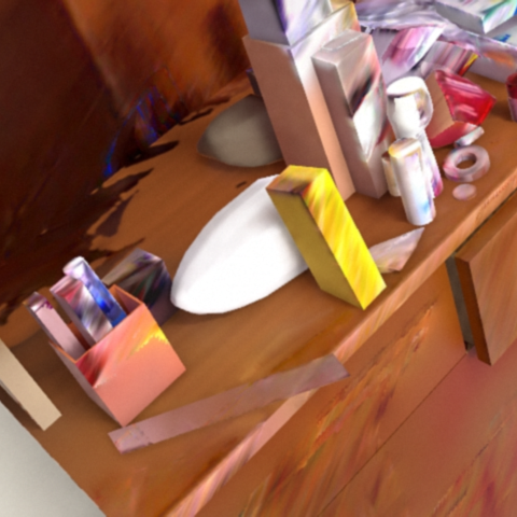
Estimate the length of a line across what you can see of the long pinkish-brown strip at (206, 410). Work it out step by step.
Actual size ≈ 21.8 cm
Endpoints: (114, 442), (342, 364)
Size in the image = sqrt((342 - 114)^2 + (442 - 364)^2) = 241 px
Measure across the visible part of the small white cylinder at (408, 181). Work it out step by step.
Actual size ≈ 3.0 cm
Endpoints: (397, 184), (428, 178)
Size in the image = sqrt((428 - 397)^2 + (184 - 178)^2) = 32 px
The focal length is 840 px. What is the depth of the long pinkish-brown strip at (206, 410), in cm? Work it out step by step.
Depth = focal length * actual size / size in the image = 840 * 21.8 / 241 = 76.0 cm
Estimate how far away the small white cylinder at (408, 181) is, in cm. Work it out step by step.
Depth = focal length * actual size / size in the image = 840 * 3.0 / 32 = 78.8 cm
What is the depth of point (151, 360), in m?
0.765
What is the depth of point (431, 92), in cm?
89.7
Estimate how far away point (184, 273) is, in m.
0.814
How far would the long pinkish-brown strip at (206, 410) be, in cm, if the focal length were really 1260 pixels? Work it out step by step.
Depth = focal length * actual size / size in the image = 1260 * 21.8 / 241 = 114.0 cm
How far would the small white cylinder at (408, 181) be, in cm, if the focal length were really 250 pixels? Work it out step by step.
Depth = focal length * actual size / size in the image = 250 * 3.0 / 32 = 23.4 cm
